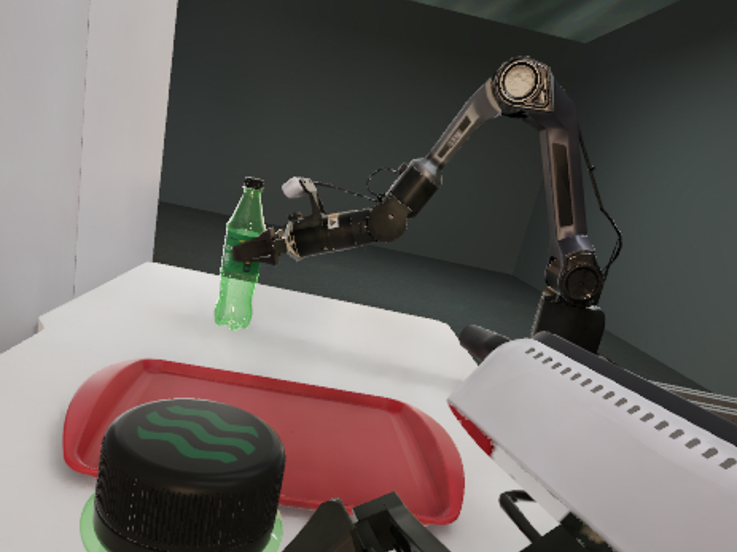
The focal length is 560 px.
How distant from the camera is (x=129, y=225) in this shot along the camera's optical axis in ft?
3.540

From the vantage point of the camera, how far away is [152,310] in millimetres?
898

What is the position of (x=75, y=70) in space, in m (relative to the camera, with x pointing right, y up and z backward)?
(-0.403, 0.276, -0.776)

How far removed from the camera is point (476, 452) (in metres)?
0.659

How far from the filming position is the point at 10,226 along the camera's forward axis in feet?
2.165

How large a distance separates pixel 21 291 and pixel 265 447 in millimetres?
759

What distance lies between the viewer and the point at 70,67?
762 millimetres

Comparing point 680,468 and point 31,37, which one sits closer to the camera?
point 680,468

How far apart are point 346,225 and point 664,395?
0.757 meters

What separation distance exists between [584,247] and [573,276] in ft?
0.137

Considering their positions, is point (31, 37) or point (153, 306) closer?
point (31, 37)

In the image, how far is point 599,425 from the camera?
0.101 m

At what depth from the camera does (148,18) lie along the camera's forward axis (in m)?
1.028

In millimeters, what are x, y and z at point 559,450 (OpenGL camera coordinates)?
(35, -33, -102)

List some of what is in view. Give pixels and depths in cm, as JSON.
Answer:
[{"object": "green bottle", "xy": [250, 220], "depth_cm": 86.5}]

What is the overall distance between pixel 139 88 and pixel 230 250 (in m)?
0.391

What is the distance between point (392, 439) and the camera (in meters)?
0.631
